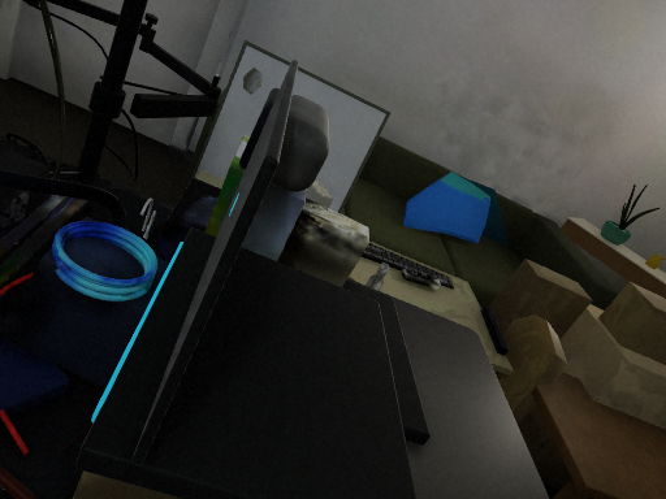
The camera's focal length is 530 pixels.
How far is the spot at pixel <402, 443> from where the picture was taken in cm? -> Around 50.5 centimetres.
In terms of distance from the camera, by what margin does the spot at pixel <319, 309> exceed the spot at pixel <181, 322> in cm? -> Around 13.4 centimetres.
Which sits in front relative to the camera, the spot at pixel <134, 248> or the spot at pixel <297, 272>? -> The spot at pixel <134, 248>.
Camera-to-spot at pixel <290, 322> range in cm? -> Around 59.0 centimetres.
